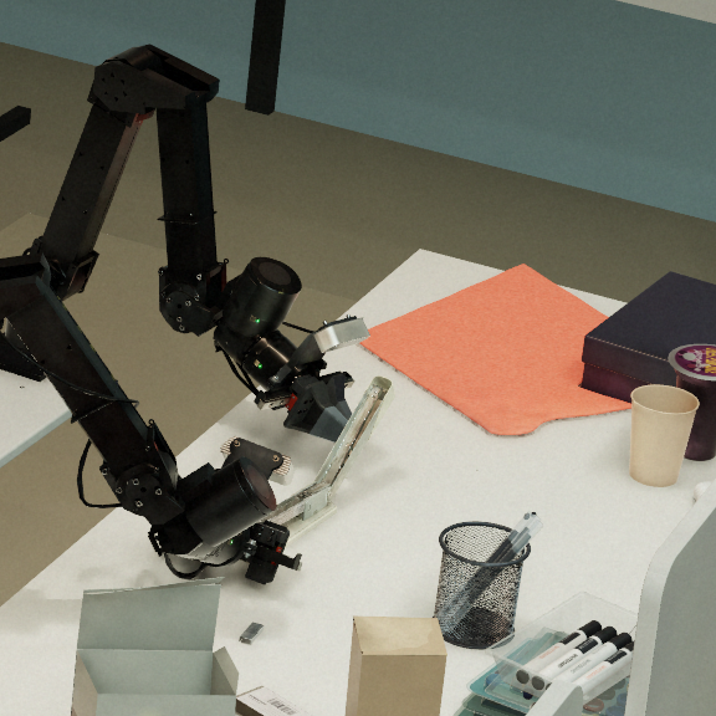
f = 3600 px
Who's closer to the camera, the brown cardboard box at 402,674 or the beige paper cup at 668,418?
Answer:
For the brown cardboard box at 402,674 versus the beige paper cup at 668,418, closer to the camera is the brown cardboard box.
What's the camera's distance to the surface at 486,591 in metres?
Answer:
In camera coordinates, the surface at 486,591 has a depth of 3.64 m.
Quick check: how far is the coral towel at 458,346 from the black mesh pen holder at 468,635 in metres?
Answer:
The straight-line distance between the coral towel at 458,346 and the black mesh pen holder at 468,635 is 0.72 m.
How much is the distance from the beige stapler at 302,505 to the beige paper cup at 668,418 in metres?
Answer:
As the crow flies, the beige stapler at 302,505 to the beige paper cup at 668,418 is 0.43 m.
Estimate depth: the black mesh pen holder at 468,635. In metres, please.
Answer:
Relative to the camera, the black mesh pen holder at 468,635 sits at a depth of 3.57 m.
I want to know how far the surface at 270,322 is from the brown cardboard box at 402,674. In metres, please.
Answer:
The brown cardboard box at 402,674 lies at a distance from the surface at 270,322 of about 0.98 m.
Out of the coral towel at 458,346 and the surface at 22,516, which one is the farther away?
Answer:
Of the two, the coral towel at 458,346 and the surface at 22,516, the farther is the surface at 22,516.
